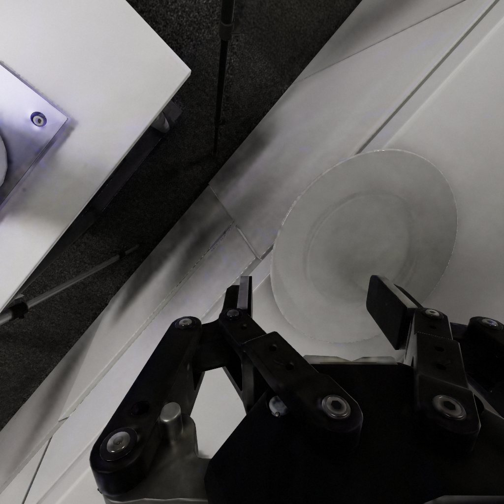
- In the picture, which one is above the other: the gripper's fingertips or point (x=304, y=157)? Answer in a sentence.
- Point (x=304, y=157) appears above the gripper's fingertips in the picture.
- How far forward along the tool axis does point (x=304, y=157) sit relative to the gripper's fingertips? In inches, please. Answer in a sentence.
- Projected onto the approach axis, the distance from the fingertips to point (x=304, y=157) comes to 13.8 inches.
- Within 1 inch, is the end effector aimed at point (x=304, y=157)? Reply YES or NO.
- NO
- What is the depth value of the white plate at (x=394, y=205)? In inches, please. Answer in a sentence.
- The white plate at (x=394, y=205) appears at a camera distance of 12.9 inches.
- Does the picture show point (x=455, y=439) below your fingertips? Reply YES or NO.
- YES.
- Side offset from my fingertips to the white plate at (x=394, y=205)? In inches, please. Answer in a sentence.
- To be in line with the white plate at (x=394, y=205), the fingertips should slide 5.3 inches to the right.
